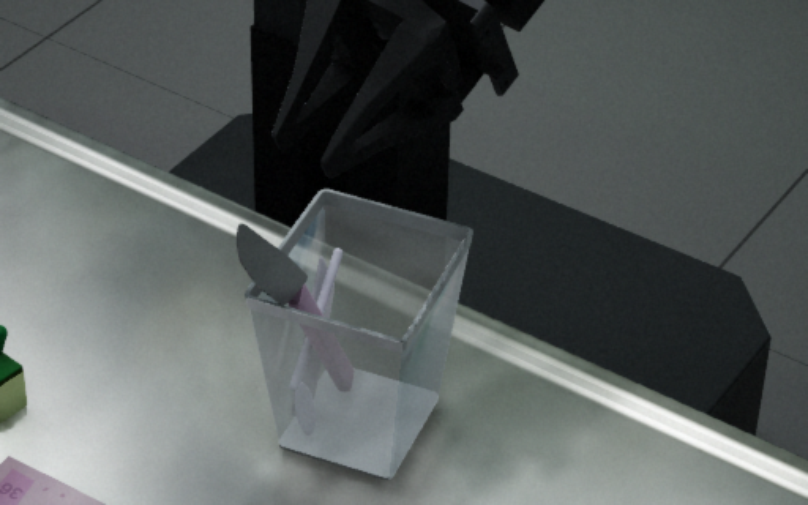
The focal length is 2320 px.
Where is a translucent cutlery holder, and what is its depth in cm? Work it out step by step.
Position in the image: (340, 411)
Edges: (311, 457), (380, 202)
Apparent size = √((380 − 311)² + (457 − 202)²) = 264 px
True size ≈ 13.7 cm
Distance = focal length × true size ÷ apparent size = 2320 × 13.7 ÷ 264 = 120.4 cm
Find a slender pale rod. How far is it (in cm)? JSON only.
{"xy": [329, 276], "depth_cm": 120.6}
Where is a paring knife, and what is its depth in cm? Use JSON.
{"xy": [276, 275], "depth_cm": 112.7}
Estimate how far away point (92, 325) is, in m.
1.288
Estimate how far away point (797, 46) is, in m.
2.934
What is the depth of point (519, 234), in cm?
222.9
